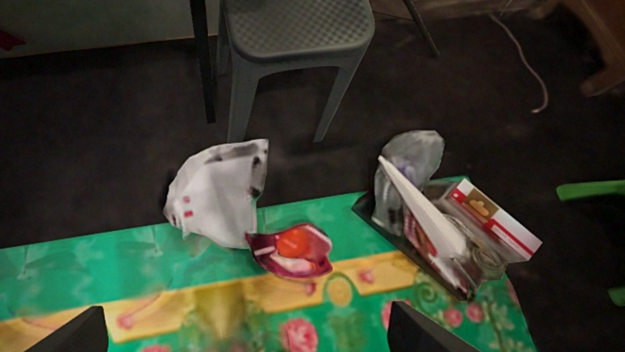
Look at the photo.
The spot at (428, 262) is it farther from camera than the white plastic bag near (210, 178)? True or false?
True.
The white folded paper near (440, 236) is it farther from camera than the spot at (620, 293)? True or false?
False.
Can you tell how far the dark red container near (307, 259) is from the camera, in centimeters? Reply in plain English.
I'd estimate 92.5 centimeters.
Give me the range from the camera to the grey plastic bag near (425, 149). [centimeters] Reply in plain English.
The grey plastic bag near (425, 149) sits about 93.2 centimeters away.
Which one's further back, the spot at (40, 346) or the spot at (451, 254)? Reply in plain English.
The spot at (451, 254) is the farther one.
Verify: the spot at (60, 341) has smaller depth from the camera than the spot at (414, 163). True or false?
True.
